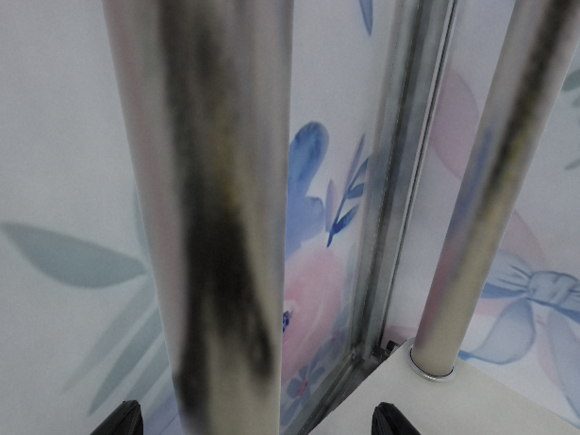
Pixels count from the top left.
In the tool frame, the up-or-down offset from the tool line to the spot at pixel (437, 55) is 10.4 cm up.
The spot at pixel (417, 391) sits 15.6 cm from the gripper's fingertips.
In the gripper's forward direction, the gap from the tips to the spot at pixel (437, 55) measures 18.3 cm.
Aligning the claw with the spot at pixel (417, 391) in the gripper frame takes 9.6 cm to the right and 8.9 cm down.
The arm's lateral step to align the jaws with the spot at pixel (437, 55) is 11.7 cm to the right.
